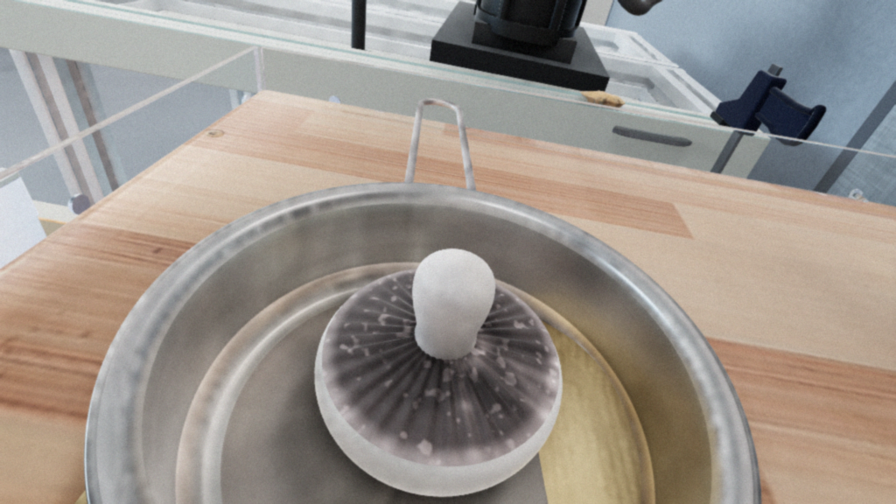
Q: Am I right that the toy mushroom is wider than 2.4 inches? Format: JSON
A: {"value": false}
